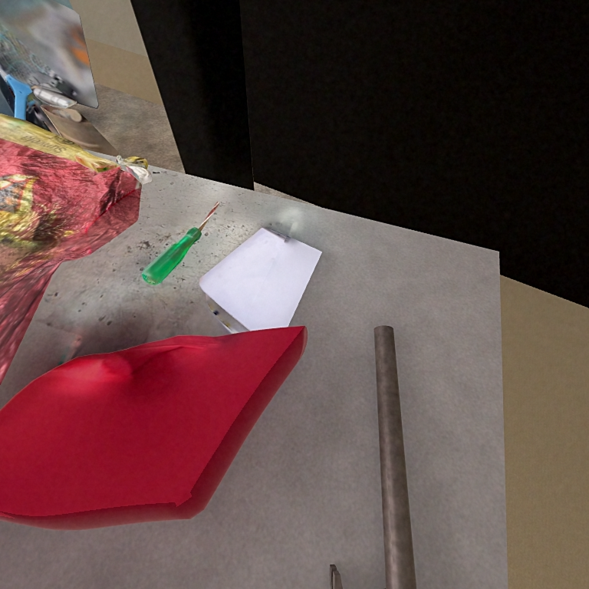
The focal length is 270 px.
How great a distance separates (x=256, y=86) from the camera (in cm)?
140.4

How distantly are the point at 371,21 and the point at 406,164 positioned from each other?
586 millimetres

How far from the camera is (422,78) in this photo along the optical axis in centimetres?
109.3

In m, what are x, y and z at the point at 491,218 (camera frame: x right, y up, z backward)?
(1.030, 0.394, -1.399)

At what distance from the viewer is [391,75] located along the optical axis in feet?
3.701

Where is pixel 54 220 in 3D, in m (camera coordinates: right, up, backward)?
(-0.331, 0.102, -0.370)

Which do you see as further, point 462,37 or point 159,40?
point 462,37

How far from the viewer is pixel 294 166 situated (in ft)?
5.510

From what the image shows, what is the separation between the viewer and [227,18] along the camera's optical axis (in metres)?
0.577

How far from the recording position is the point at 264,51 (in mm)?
1266

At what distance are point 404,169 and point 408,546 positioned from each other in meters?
1.540

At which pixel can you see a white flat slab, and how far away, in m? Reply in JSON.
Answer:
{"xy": [250, 274], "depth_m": 0.336}

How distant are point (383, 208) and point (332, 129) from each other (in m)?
0.534

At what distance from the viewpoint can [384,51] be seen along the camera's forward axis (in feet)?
3.538

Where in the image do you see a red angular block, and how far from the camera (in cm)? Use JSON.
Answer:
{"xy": [203, 400], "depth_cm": 20.9}

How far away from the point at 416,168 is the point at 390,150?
16.1 centimetres

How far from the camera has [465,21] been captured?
928 mm

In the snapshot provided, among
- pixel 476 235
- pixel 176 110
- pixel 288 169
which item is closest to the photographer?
pixel 176 110

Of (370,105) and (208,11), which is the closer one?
(208,11)

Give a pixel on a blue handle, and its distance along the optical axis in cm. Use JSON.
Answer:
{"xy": [16, 77], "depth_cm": 123.8}
